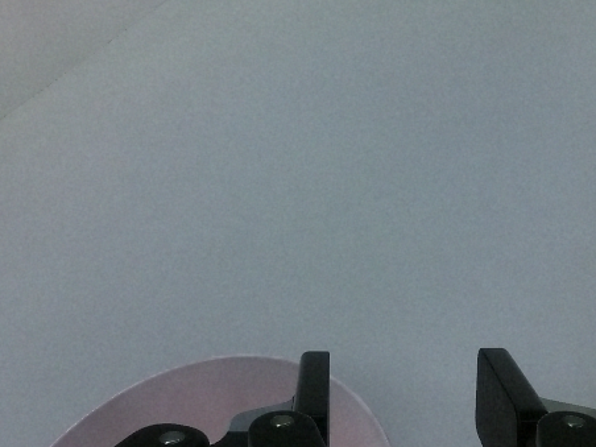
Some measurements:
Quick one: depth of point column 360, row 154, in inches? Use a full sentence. Relative to the camera, point column 360, row 154 sits at a depth of 15.6 inches.
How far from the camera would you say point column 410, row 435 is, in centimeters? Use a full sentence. Point column 410, row 435 lies at roughly 23.6 centimeters from the camera.
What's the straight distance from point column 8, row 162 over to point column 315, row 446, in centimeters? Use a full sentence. In the real scene, point column 8, row 162 and point column 315, row 446 are separated by 48.2 centimeters, point to point.
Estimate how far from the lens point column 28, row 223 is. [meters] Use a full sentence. In camera coordinates, point column 28, row 223 has a depth of 0.445 meters.
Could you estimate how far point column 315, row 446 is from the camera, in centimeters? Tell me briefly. Point column 315, row 446 sits 11.3 centimeters from the camera.
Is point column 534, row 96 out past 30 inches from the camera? No
